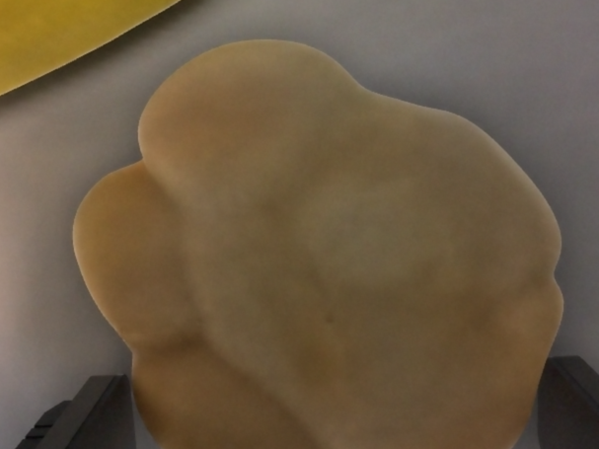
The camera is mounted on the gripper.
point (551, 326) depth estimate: 119mm.
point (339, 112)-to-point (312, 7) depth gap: 35mm.
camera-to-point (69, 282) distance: 159mm.
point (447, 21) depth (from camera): 147mm.
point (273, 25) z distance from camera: 147mm.
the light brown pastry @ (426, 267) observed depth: 116mm.
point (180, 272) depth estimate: 122mm.
